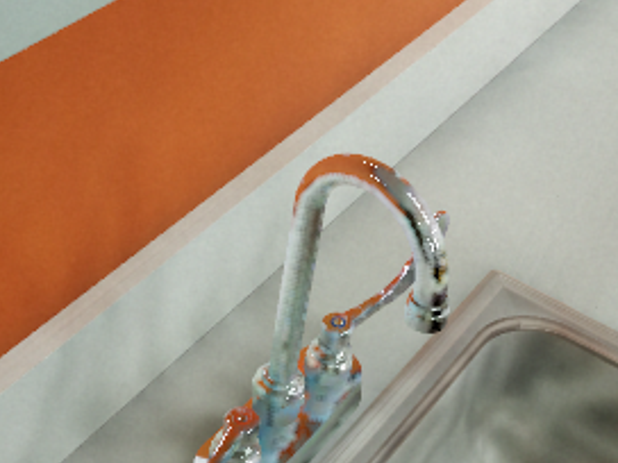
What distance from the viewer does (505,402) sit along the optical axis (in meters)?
0.993

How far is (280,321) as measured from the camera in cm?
76.6

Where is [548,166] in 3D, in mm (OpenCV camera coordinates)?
(203, -55, 1099)

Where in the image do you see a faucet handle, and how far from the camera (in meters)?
[335,334], 0.823 meters

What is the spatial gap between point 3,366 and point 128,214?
0.115 metres

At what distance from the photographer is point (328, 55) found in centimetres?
90.7

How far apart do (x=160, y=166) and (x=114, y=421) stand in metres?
0.171

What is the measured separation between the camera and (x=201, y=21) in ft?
2.430

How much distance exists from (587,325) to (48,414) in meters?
0.402

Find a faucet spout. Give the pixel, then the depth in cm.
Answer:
[421, 309], 67.4 cm

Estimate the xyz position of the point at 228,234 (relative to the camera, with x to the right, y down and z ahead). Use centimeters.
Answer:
(-5.2, 0.2, 85.9)

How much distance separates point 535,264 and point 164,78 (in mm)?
383

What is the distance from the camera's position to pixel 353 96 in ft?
3.152

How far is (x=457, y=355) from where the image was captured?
912mm

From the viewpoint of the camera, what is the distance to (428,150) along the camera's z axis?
109.4cm

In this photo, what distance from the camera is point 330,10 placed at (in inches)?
34.51
